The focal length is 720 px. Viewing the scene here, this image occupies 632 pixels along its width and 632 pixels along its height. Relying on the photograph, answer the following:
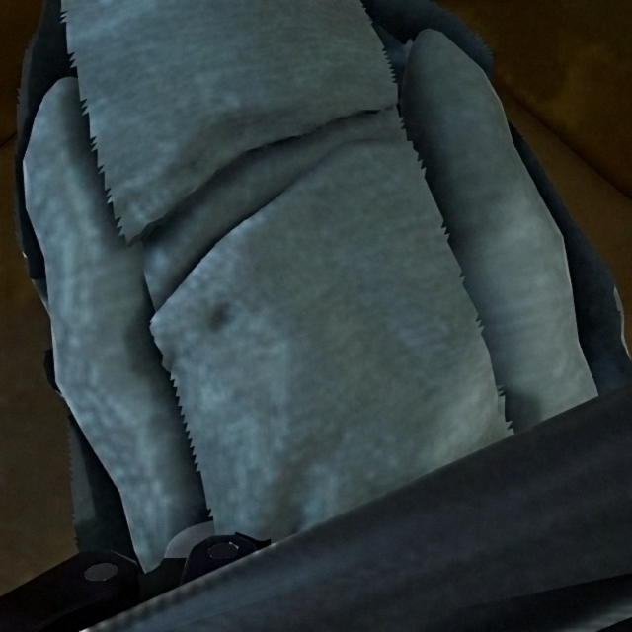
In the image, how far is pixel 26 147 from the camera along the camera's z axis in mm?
159

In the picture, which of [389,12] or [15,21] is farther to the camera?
[15,21]

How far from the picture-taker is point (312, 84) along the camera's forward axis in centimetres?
13.0

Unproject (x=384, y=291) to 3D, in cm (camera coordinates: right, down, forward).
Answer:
(1.3, -0.4, 13.2)

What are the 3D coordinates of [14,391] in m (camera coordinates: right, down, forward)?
(-0.181, 0.045, 0.433)

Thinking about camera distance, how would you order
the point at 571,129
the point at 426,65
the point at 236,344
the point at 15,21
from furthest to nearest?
the point at 571,129 > the point at 15,21 > the point at 426,65 > the point at 236,344

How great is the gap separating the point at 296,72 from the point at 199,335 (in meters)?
0.050

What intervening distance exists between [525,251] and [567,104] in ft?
1.046

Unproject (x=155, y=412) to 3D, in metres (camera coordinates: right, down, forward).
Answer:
(-0.032, 0.019, 0.146)

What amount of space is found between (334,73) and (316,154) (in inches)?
0.58

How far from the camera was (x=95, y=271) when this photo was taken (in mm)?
142

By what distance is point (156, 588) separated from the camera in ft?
0.394

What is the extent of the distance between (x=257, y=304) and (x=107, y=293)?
3.3cm

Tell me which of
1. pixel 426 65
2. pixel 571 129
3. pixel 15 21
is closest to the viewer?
pixel 426 65

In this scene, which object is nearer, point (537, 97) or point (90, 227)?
point (90, 227)

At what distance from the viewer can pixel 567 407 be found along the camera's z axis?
0.509ft

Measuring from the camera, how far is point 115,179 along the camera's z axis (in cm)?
13.5

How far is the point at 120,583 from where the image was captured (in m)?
0.112

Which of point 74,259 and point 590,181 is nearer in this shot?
point 74,259

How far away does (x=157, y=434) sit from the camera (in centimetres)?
14.7

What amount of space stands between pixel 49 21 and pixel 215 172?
6.7 cm

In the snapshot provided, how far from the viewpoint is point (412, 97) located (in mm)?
153

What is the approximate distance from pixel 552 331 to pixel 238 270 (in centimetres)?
6.8
